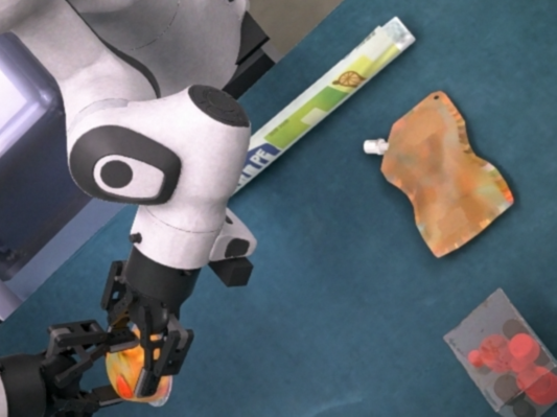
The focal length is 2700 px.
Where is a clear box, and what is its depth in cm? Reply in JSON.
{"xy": [523, 370], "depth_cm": 277.7}
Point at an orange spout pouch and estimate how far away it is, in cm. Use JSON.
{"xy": [450, 202], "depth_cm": 292.4}
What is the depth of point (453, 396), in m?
2.887
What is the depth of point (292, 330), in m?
2.995
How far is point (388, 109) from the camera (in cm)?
304.0
